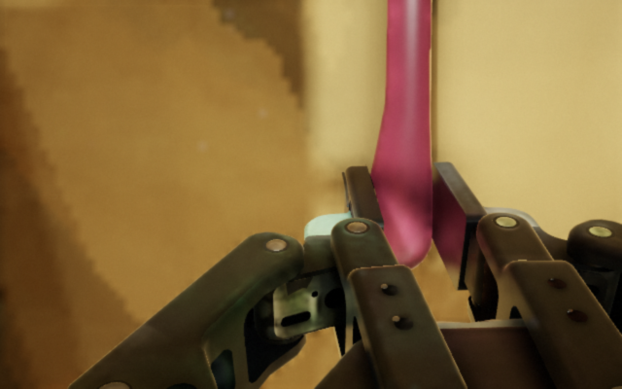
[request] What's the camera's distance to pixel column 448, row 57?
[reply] 16.5 cm.
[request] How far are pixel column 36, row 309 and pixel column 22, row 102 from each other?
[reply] 8.7 cm.
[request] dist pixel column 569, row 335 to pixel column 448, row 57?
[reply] 10.0 cm.
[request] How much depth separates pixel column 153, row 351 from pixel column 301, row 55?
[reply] 7.8 cm.
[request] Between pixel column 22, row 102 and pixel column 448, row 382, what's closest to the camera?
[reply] Pixel column 448, row 382.
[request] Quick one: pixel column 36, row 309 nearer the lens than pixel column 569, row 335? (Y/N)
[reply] N.
